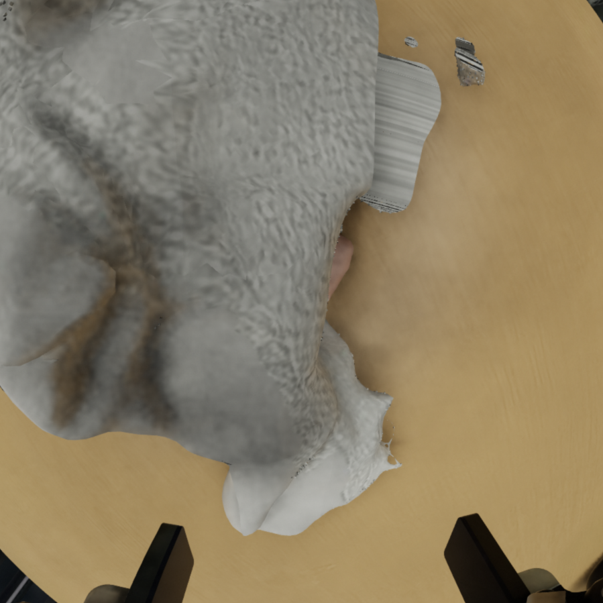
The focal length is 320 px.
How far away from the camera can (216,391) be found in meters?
0.085

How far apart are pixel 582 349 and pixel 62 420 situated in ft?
0.902

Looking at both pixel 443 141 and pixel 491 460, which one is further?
pixel 491 460

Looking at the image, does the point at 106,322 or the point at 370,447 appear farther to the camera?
the point at 370,447

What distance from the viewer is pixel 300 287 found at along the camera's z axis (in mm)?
80

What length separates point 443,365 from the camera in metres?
0.164

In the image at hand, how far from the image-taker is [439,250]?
0.154 m

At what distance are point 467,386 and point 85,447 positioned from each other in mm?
250

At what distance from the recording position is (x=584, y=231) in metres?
0.152

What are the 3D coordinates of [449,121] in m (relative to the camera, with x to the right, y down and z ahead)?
(0.080, -0.096, 0.143)

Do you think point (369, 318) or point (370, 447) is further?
point (369, 318)

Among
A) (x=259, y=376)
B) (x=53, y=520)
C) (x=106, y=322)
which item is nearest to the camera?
(x=106, y=322)

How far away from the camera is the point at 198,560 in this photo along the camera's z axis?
0.624ft

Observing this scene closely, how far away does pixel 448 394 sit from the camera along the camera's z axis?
167mm

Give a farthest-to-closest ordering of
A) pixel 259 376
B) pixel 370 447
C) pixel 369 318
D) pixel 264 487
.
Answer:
pixel 369 318 > pixel 370 447 > pixel 264 487 > pixel 259 376

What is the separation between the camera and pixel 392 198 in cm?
10.8

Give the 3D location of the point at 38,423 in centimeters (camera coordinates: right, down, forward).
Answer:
(-6.3, 3.0, 5.6)

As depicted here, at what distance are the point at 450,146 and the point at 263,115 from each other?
127 millimetres

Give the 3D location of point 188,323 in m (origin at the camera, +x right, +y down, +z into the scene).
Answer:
(-0.028, 0.005, 0.076)

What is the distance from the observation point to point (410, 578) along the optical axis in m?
0.198

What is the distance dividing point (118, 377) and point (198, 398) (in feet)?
0.078

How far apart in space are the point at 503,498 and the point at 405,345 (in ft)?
0.543

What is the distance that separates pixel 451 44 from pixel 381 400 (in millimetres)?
201
